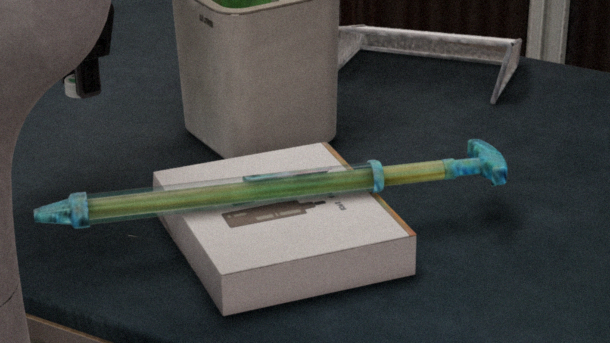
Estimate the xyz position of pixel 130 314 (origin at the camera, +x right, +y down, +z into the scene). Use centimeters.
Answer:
(-13.9, 11.4, 103.4)

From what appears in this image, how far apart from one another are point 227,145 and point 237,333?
306 millimetres

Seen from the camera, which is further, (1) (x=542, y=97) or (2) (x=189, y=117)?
(1) (x=542, y=97)

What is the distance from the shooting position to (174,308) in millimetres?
1042

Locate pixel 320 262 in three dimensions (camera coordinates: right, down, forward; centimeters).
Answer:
(1.3, 7.3, 104.1)

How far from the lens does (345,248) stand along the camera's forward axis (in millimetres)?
1045

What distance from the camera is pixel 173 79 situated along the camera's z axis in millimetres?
1486

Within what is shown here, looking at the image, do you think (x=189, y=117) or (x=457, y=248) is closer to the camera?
(x=457, y=248)

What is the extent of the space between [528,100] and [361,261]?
437mm

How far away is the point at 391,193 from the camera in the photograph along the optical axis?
1.218 metres

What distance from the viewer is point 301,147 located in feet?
4.004

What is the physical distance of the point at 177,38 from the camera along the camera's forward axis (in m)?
1.302

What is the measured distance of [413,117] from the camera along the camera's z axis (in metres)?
1.379

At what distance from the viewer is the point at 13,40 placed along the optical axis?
638mm

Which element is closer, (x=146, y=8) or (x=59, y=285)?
(x=59, y=285)

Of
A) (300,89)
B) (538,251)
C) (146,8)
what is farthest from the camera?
(146,8)

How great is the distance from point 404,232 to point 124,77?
0.541 meters

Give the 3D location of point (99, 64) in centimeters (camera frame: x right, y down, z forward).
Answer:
(-24.3, -12.7, 153.4)

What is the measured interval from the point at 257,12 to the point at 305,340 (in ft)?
1.158

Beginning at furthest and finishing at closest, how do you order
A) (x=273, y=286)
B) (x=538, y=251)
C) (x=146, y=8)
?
1. (x=146, y=8)
2. (x=538, y=251)
3. (x=273, y=286)

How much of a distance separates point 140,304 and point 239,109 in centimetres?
27.0

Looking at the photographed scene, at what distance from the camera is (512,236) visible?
1.141 meters

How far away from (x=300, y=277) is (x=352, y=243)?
0.051 metres
